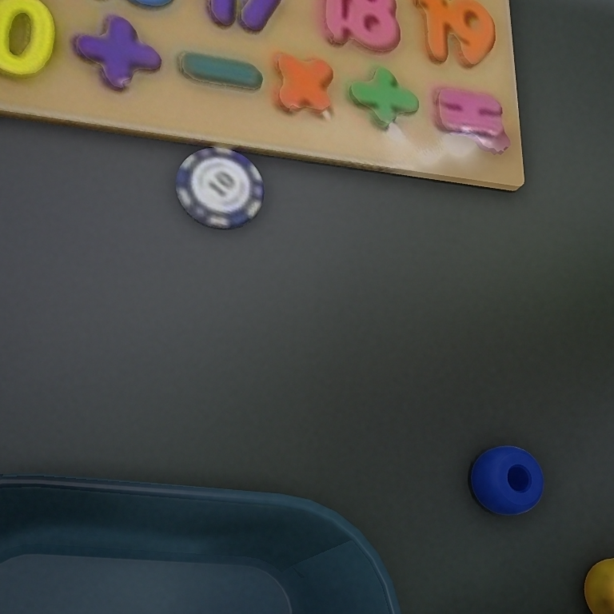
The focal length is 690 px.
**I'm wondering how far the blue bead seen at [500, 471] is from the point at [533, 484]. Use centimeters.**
Around 1.6cm.

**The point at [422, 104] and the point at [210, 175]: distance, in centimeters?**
My estimate is 11.6cm.

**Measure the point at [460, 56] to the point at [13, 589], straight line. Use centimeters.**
Best guess: 31.6cm.

